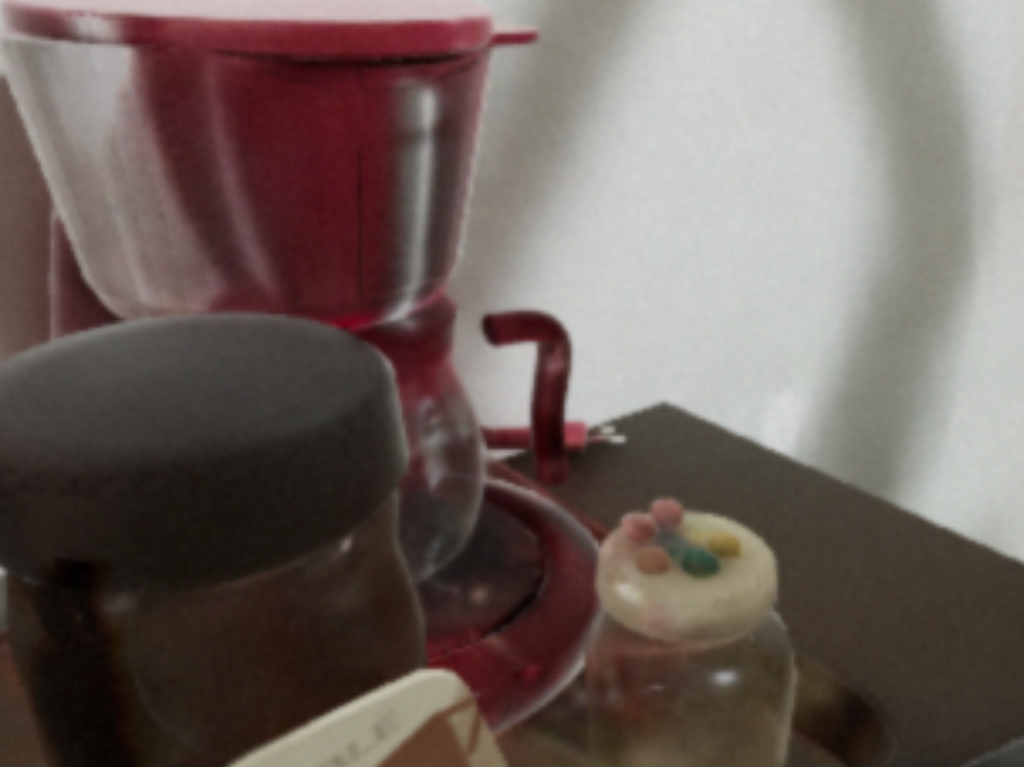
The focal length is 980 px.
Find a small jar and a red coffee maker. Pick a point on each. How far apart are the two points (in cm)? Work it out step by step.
Small jar: pixel (731, 704), depth ≈ 30.7 cm
Red coffee maker: pixel (231, 143), depth ≈ 29.3 cm
Gap across the image ≈ 22.8 cm
Depth gap = 30.7 - 29.3 = 1.4 cm
Distance = √(gap across the image² + depth gap²) = √(22.8² + 1.4²) = 22.8 cm
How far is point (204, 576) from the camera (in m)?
0.173
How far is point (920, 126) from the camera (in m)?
0.790
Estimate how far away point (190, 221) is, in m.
0.307
